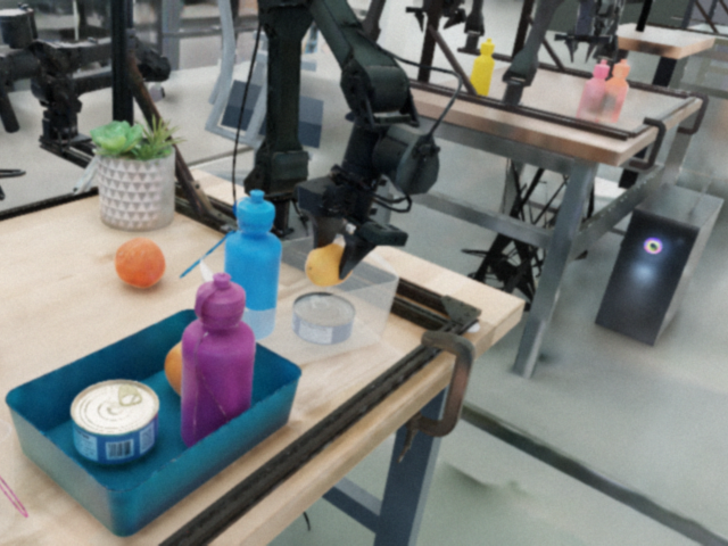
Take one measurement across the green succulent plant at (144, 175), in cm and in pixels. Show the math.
True size: about 18.7 cm
Opposite edges: (138, 121), (151, 231)
Size in the image = sqrt((151 - 138)^2 + (231 - 121)^2) = 111 px
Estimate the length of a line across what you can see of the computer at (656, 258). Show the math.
True size: about 63.8 cm
Opposite edges: (625, 335), (685, 189)
Size in the image = sqrt((685 - 625)^2 + (335 - 189)^2) = 158 px
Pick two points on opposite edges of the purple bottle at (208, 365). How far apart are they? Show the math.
True size: about 6.9 cm
Opposite edges: (182, 365), (253, 365)
Size in the image = 253 - 182 = 71 px
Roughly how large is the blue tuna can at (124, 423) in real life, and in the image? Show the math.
True size: about 8.2 cm
Opposite edges: (72, 423), (158, 423)
Size in the image = 158 - 72 = 86 px
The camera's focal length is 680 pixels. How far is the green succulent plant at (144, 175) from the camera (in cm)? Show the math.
Depth = focal length * true size / size in the image = 680 * 18.7 / 111 = 114.6 cm
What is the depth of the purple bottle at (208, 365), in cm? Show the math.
Depth = focal length * true size / size in the image = 680 * 6.9 / 71 = 66.1 cm
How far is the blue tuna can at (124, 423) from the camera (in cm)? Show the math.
Depth = focal length * true size / size in the image = 680 * 8.2 / 86 = 64.8 cm
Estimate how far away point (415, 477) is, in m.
1.213
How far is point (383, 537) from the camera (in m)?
1.317
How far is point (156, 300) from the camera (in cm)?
96.5
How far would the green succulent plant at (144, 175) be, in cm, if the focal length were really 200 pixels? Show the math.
Depth = focal length * true size / size in the image = 200 * 18.7 / 111 = 33.7 cm
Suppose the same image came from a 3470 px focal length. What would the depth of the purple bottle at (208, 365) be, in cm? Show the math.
Depth = focal length * true size / size in the image = 3470 * 6.9 / 71 = 337.2 cm
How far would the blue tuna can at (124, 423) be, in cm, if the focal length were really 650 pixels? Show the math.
Depth = focal length * true size / size in the image = 650 * 8.2 / 86 = 62.0 cm
